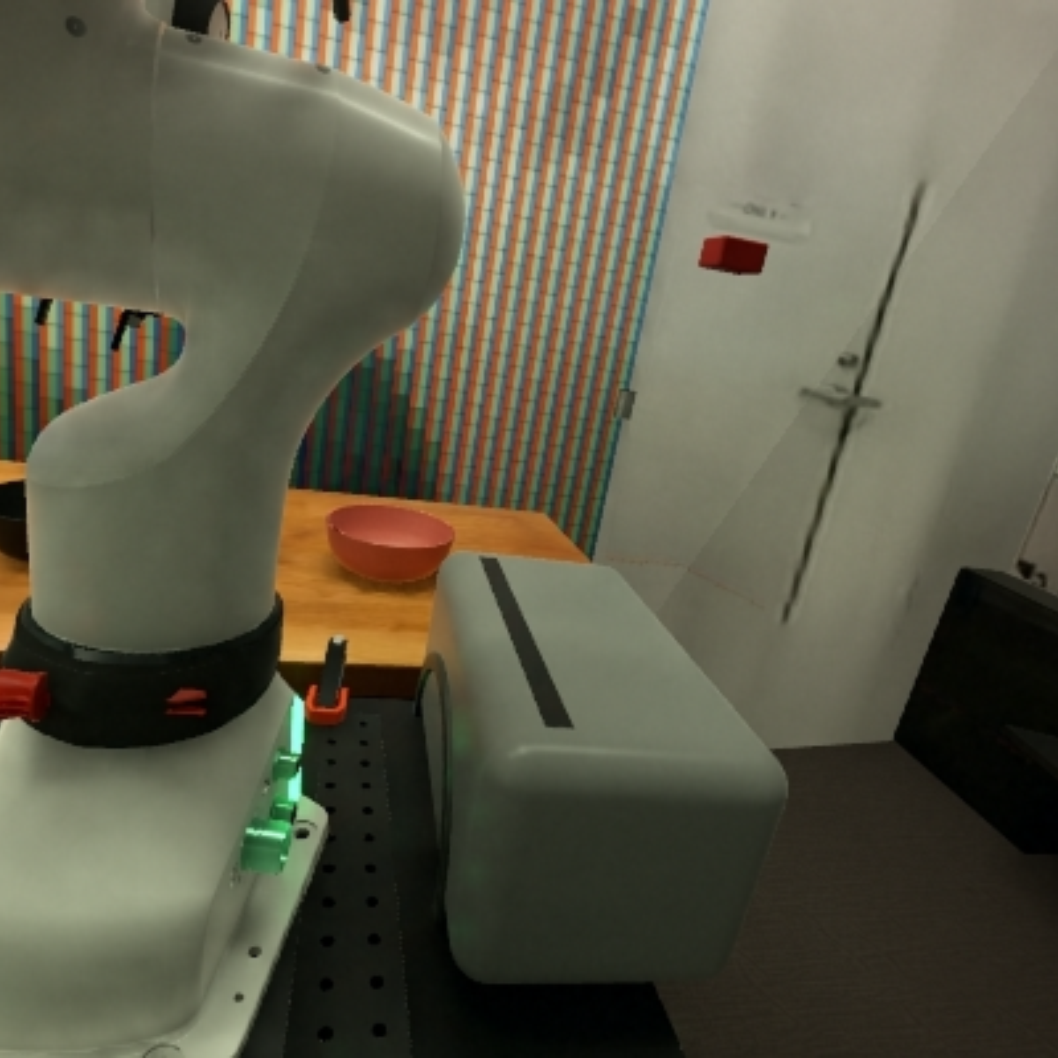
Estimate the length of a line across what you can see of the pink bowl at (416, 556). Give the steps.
Physical span ≈ 15.5 cm
Edges: (327, 543), (452, 543)
Span in pixels = 452 - 327 = 125 px
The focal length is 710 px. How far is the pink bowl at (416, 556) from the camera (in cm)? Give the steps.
Depth = focal length × physical span / span in pixels = 710 × 15.5 / 125 = 88.0 cm
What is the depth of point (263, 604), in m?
0.35
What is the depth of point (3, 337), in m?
1.25
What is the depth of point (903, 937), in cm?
147.1
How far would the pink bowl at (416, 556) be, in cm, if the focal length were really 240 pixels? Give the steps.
Depth = focal length × physical span / span in pixels = 240 × 15.5 / 125 = 29.8 cm
